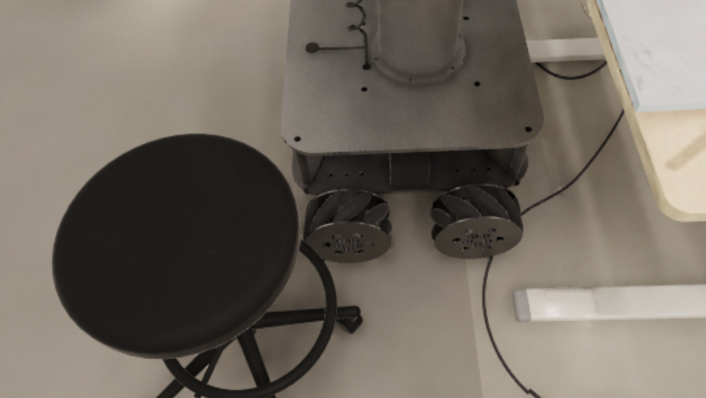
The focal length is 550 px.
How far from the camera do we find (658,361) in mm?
1057

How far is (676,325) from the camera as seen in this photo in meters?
1.093

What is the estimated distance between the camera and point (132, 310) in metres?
0.641

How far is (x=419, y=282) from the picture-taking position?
1.175m

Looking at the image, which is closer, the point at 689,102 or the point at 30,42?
the point at 689,102

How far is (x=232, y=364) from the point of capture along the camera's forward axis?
110.4cm

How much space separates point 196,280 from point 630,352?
34.11 inches

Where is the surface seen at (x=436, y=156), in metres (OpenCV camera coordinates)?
(0.174, -0.089, 1.151)

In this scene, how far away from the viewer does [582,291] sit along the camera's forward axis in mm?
1113

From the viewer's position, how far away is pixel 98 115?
148.3 cm

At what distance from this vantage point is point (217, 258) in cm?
67.1

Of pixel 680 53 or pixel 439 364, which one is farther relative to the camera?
pixel 439 364

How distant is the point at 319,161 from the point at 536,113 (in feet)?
1.452

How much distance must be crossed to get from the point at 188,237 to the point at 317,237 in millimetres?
421

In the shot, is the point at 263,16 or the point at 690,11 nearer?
the point at 690,11

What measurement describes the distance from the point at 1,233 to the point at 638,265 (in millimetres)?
1449

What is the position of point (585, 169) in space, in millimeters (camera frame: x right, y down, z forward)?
(548, -69, 1294)
